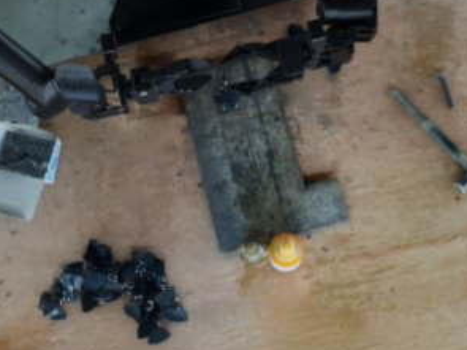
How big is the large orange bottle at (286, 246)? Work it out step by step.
Physical size ≈ 8.0 cm
Edge pixels: (286, 233), (286, 270)
Size in pixels = 270 − 233 = 37 px
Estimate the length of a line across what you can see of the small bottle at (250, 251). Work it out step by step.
Physical size ≈ 6.3 cm
Edge pixels: (239, 251), (269, 251)
Size in pixels = 269 − 239 = 30 px
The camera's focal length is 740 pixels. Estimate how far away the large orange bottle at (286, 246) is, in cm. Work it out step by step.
Distance from the camera = focal length × physical size / size in pixels = 740 × 8.0 / 37 = 160.0 cm
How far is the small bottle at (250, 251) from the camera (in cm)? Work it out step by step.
Distance from the camera = focal length × physical size / size in pixels = 740 × 6.3 / 30 = 155.4 cm
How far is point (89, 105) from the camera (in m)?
1.490
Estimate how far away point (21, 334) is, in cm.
163.3
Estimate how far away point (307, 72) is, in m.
1.747
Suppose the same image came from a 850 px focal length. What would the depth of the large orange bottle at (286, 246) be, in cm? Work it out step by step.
Distance from the camera = focal length × physical size / size in pixels = 850 × 8.0 / 37 = 183.8 cm
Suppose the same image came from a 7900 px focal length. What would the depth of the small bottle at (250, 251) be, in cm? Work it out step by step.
Distance from the camera = focal length × physical size / size in pixels = 7900 × 6.3 / 30 = 1659.0 cm
